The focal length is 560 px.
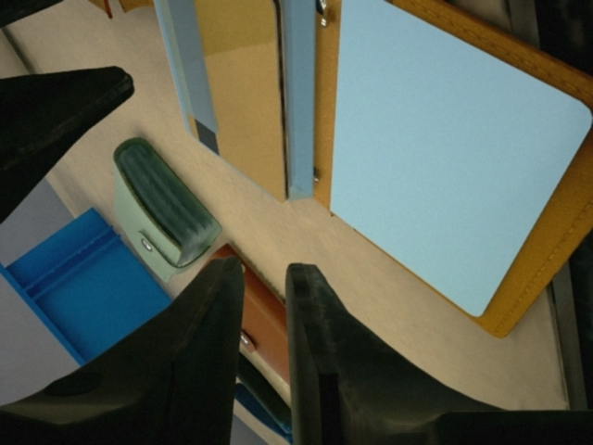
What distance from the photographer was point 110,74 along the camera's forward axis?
0.741 ft

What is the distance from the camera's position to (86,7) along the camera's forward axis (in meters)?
0.278

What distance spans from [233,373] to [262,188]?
93 mm

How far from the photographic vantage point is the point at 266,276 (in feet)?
1.097

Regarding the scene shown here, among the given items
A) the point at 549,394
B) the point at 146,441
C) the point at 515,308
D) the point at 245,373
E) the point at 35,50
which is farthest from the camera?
the point at 245,373

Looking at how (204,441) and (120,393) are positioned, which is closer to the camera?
(120,393)

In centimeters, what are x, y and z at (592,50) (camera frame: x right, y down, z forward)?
(6.3, -3.6, 11.9)

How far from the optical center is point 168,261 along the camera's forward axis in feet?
1.185

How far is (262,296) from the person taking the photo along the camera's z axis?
0.333 metres

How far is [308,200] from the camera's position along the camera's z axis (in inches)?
9.22

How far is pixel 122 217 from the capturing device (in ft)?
1.322

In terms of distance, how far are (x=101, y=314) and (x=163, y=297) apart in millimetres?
65

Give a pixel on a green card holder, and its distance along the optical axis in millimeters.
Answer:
(165, 200), 335 millimeters

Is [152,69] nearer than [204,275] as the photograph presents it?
No

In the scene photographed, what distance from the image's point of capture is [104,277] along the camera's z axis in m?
0.590

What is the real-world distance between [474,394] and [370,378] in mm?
174

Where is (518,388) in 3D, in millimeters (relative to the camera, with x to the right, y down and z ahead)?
(81, 61, 206)

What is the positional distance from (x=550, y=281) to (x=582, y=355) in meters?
0.044
